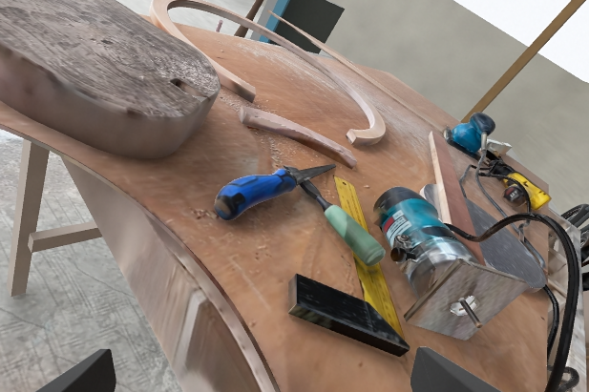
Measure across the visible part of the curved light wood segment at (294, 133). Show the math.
Actual size ≈ 21.7 cm
Endpoints: (239, 110), (355, 159)
Size in pixels = √((355 − 239)² + (159 − 110)²) = 126 px
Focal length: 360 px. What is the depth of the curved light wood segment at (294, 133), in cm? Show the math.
Depth = focal length × actual size / size in pixels = 360 × 21.7 / 126 = 62.0 cm
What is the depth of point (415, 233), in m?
0.418
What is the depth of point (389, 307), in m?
0.374
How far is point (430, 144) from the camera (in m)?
1.032
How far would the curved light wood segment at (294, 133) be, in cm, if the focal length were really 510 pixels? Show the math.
Depth = focal length × actual size / size in pixels = 510 × 21.7 / 126 = 87.8 cm
